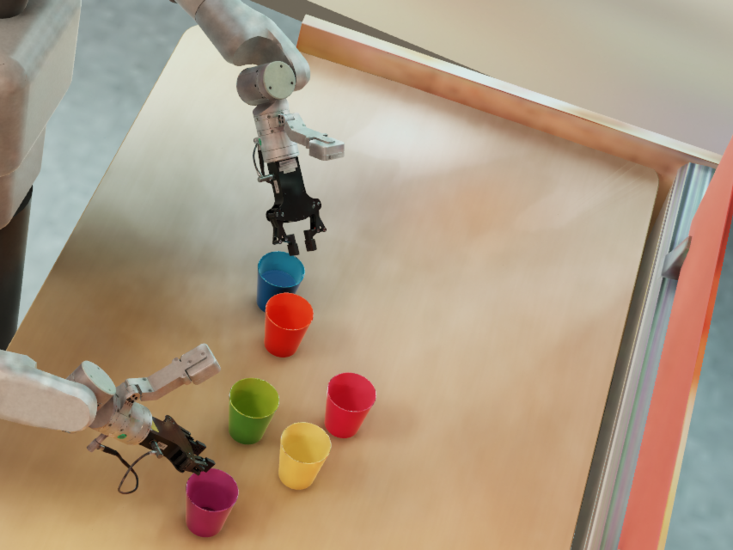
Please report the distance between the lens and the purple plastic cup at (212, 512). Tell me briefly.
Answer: The z-distance from the camera to the purple plastic cup at (212, 512) is 2.80 m.
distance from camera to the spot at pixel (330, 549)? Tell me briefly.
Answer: Along the camera's viewing axis, the spot at pixel (330, 549) is 2.90 m out.
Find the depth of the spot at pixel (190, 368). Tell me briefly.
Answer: The range from the camera to the spot at pixel (190, 368) is 2.67 m.
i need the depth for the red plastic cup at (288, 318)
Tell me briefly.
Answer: Along the camera's viewing axis, the red plastic cup at (288, 318) is 3.13 m out.
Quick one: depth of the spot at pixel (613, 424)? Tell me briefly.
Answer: The distance from the camera to the spot at pixel (613, 424) is 3.19 m.
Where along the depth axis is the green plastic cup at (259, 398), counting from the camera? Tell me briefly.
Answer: From the lens, the green plastic cup at (259, 398) is about 3.00 m away.
